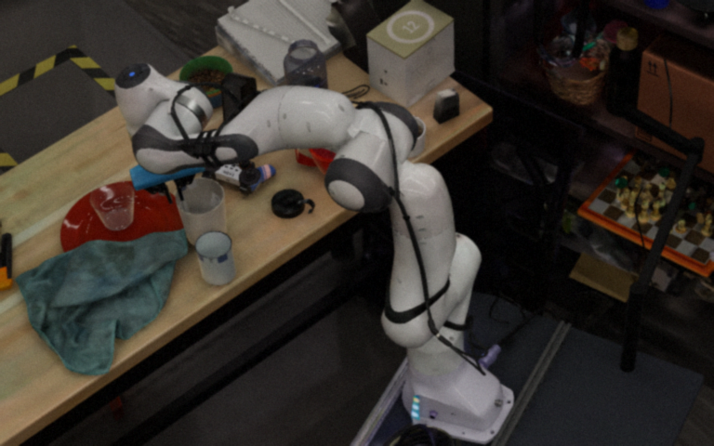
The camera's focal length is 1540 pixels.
distance from camera to the teal towel near x=117, y=290 - 3.03 m
sensor-to-small clear cup near x=112, y=218 distance - 3.12 m
spatial distance the teal towel near x=117, y=290 to the small tapered block near x=442, y=101 - 0.81 m
